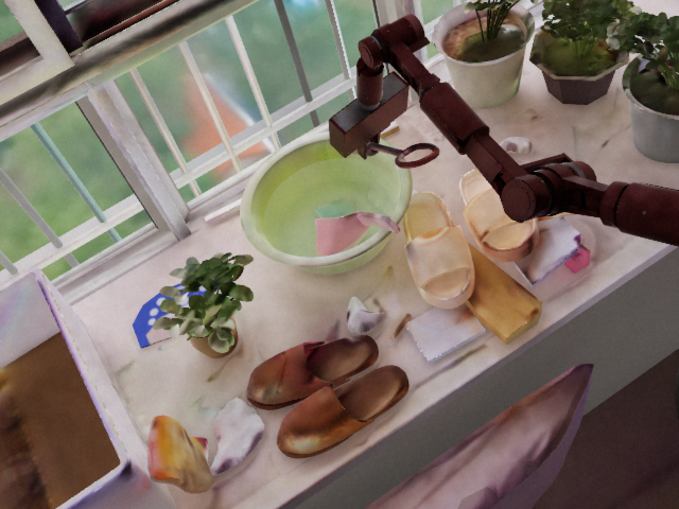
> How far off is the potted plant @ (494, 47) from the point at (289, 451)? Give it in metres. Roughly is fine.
1.0 m
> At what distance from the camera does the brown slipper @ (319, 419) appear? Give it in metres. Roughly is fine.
1.3 m
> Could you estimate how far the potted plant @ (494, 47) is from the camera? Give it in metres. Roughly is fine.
1.7 m
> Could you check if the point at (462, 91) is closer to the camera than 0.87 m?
no
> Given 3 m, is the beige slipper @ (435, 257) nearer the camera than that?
yes
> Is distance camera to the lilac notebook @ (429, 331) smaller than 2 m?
yes
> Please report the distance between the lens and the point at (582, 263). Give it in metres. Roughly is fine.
1.5 m
